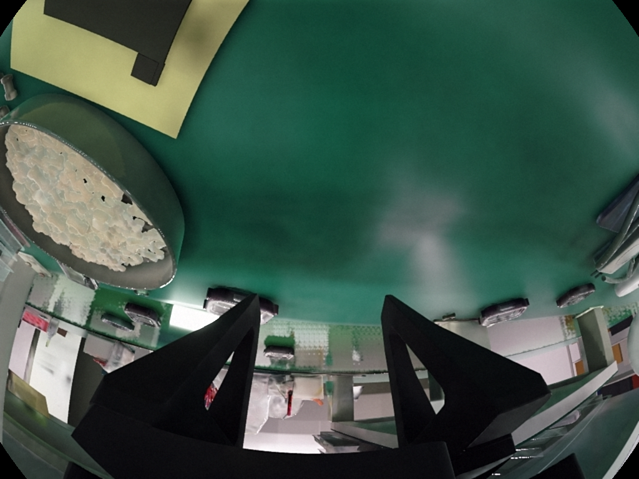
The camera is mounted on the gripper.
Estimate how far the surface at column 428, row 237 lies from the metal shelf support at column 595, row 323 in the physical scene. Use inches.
20.0 inches

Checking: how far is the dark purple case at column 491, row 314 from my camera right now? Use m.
0.187 meters

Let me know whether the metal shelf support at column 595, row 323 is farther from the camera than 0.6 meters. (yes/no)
No

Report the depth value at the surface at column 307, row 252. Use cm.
12.3 centimeters

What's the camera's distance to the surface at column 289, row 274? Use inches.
5.6 inches

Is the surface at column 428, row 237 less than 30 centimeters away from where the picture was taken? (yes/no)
Yes

